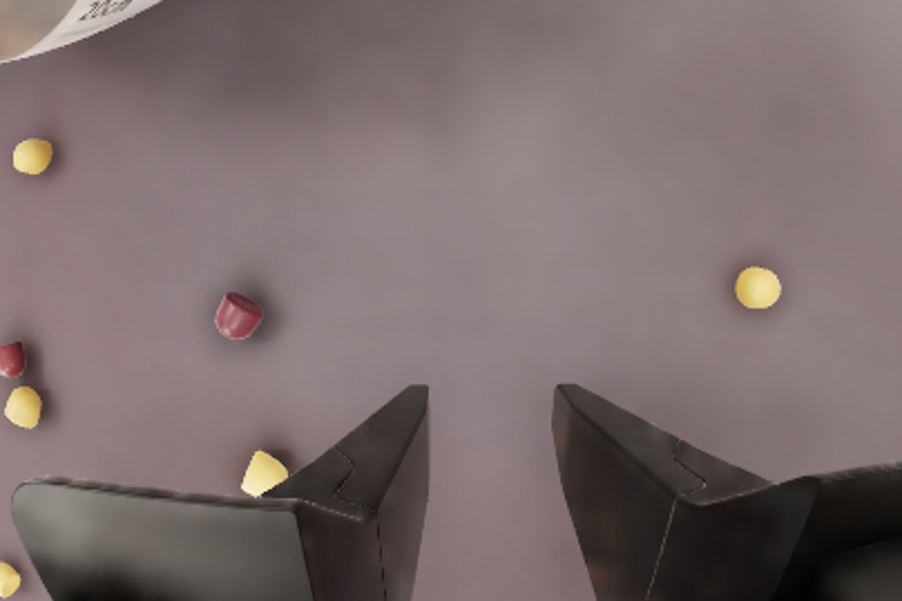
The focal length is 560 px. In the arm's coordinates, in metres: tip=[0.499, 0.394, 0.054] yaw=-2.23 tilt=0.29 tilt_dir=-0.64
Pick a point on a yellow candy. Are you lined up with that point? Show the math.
Yellow candy: at (766, 291)
Spot straight below the gripper: (477, 371)
Error right in the picture ≈ 0.088 m
Error up in the picture ≈ 0.025 m
Picture right, in the arm's axes = (cos(yaw), sin(yaw)) = (cos(-2.23), sin(-2.23)) = (-0.612, -0.790)
Picture up, in the arm's axes = (-sin(yaw), cos(yaw)) = (0.790, -0.612)
Move = error right × picture right + error up × picture up = 0.088 × (-0.612, -0.790) + 0.025 × (0.790, -0.612) = (-0.034, -0.085) m
Goal = tip + move = (0.499, 0.394) + (-0.034, -0.085) = (0.465, 0.309) m
Distance to move = √((-0.034)² + (-0.085)²) = 0.092 m
Lined up (within 0.02 m)? 0.092 ≥ 0.02, so no
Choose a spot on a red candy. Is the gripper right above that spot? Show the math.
Red candy: at (244, 316)
Spot straight below the gripper: (477, 371)
Error right in the picture ≈ -0.066 m
Error up in the picture ≈ 0.017 m
Picture right, in the arm's axes = (cos(yaw), sin(yaw)) = (cos(-2.23), sin(-2.23)) = (-0.612, -0.790)
Picture up, in the arm's axes = (-sin(yaw), cos(yaw)) = (0.790, -0.612)
Move = error right × picture right + error up × picture up = -0.066 × (-0.612, -0.790) + 0.017 × (0.790, -0.612) = (0.054, 0.042) m
Goal = tip + move = (0.499, 0.394) + (0.054, 0.042) = (0.553, 0.436) m
Distance to move = √(0.054² + 0.042²) = 0.068 m
Lined up (within 0.02 m)? 0.068 ≥ 0.02, so no
